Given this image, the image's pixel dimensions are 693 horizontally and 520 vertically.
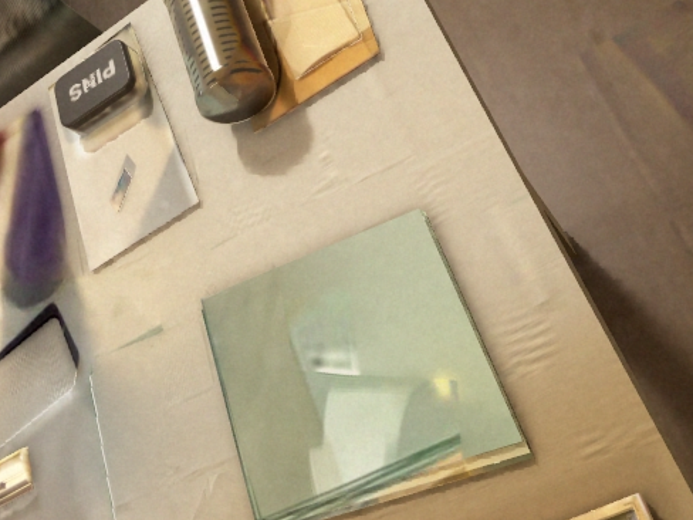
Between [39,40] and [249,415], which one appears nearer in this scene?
[249,415]

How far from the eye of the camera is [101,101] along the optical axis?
2.876 feet

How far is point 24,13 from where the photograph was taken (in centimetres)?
165.4

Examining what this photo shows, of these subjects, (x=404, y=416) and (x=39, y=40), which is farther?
(x=39, y=40)

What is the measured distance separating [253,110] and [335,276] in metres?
0.20

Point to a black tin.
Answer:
[84, 107]

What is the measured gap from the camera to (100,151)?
896 millimetres

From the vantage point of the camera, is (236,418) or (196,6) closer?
(236,418)

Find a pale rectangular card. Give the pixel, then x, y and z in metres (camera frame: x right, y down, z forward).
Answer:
(145,158), at (-0.206, -0.104, 0.863)

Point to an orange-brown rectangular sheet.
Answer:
[294, 95]

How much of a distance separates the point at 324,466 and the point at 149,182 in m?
0.35

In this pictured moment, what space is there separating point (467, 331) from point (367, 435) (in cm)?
11.3

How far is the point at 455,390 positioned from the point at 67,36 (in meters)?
1.42

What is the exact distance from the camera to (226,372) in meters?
0.73

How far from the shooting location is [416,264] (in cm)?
68.0

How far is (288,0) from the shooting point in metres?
0.83

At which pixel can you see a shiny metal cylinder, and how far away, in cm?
(196, 12), 79.1 cm

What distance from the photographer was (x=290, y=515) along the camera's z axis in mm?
669

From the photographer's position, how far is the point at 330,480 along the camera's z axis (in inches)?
25.95

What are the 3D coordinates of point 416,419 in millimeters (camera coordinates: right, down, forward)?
(54, 122, 642)

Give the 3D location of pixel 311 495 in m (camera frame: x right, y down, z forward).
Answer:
(-0.027, 0.185, 0.663)
